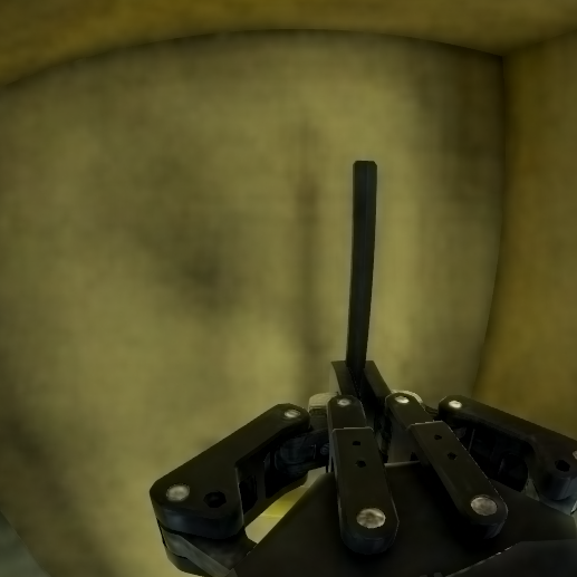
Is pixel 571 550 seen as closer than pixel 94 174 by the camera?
Yes

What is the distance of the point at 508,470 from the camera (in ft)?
0.328

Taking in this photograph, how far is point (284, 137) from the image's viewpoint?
0.155m

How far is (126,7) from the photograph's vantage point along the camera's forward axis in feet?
0.321

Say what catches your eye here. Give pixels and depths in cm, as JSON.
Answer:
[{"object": "large hex key", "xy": [353, 349], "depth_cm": 14.8}]

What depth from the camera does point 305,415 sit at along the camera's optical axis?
0.112 metres

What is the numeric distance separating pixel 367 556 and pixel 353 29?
18.7 centimetres

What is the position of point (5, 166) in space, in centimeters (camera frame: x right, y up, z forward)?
(-14.6, 6.8, 14.9)

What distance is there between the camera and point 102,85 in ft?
0.465

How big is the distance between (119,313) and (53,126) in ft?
0.335

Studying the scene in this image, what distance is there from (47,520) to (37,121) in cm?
31.1

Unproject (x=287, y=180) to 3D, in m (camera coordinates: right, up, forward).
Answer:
(0.000, 0.048, 0.161)

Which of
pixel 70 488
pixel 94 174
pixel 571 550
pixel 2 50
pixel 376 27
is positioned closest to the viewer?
pixel 571 550

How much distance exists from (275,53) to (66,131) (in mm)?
103

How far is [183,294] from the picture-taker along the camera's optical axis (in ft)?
0.573

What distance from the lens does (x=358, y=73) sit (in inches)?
5.77

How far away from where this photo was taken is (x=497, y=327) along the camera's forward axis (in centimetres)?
17.5

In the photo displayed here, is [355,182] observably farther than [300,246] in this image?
No
